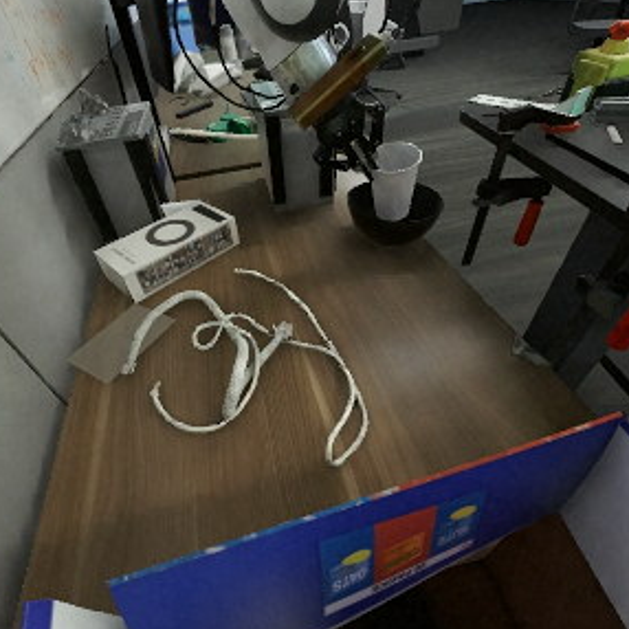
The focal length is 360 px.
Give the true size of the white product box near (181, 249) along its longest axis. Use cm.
approx. 24 cm
